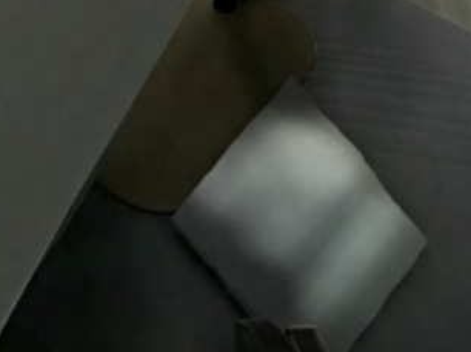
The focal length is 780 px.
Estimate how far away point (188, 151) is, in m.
0.20
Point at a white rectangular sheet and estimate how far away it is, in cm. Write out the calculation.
Location: (293, 231)
Endpoints: (223, 154), (387, 297)
Apparent size = √((387 - 223)² + (297 - 154)²) = 218 px
Real size ≈ 5.3 cm
Depth = focal length · real size / apparent size = 780 · 5.3 / 218 = 19.0 cm
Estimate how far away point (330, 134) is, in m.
0.20
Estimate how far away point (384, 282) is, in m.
0.18
